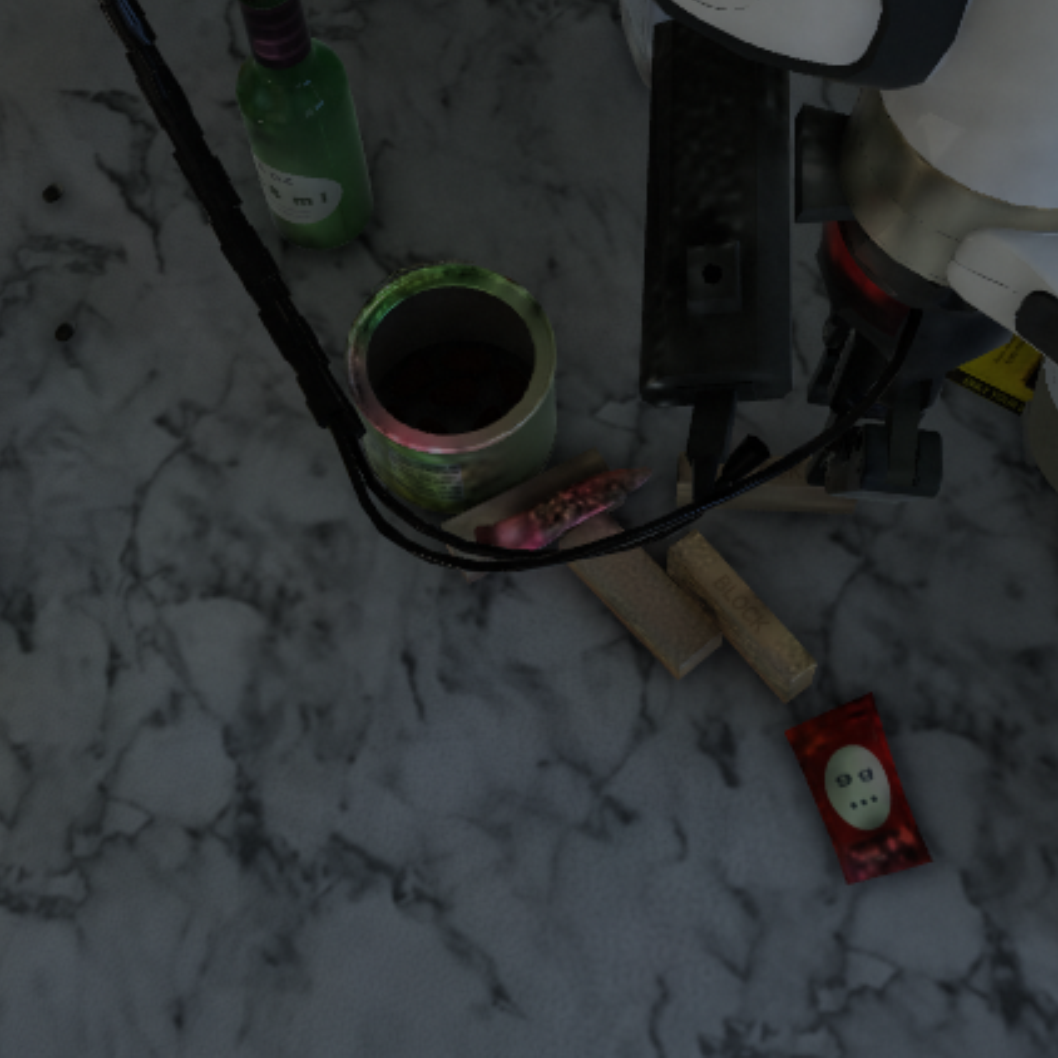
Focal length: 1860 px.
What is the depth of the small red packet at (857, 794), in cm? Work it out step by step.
Physical size: about 6.8 cm
Edge pixels: (828, 712), (886, 874)
Size in the image = sqrt((886 - 828)^2 + (874 - 712)^2) = 172 px
Distance = focal length * physical size / size in the image = 1860 * 6.8 / 172 = 73.5 cm
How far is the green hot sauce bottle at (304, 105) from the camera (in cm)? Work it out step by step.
Physical size: about 4.7 cm
Edge pixels: (243, 121), (350, 94)
Size in the image = sqrt((350 - 243)^2 + (121 - 94)^2) = 110 px
Distance = focal length * physical size / size in the image = 1860 * 4.7 / 110 = 79.5 cm
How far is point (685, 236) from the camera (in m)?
0.563
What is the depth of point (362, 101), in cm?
90.1
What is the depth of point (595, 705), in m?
0.760
